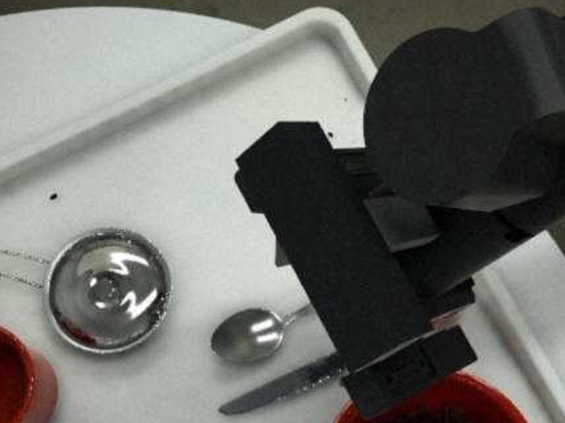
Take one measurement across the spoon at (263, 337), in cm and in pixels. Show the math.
Physical size ≈ 3.9 cm
Edge pixels: (261, 307), (265, 355)
Size in the image = sqrt((265 - 261)^2 + (355 - 307)^2) = 48 px
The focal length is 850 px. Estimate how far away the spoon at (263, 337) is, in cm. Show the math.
Distance from the camera = focal length * physical size / size in the image = 850 * 3.9 / 48 = 69.1 cm
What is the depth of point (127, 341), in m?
0.657
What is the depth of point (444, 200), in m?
0.273
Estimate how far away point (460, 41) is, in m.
0.268
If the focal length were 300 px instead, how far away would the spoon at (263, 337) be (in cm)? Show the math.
Distance from the camera = focal length * physical size / size in the image = 300 * 3.9 / 48 = 24.4 cm
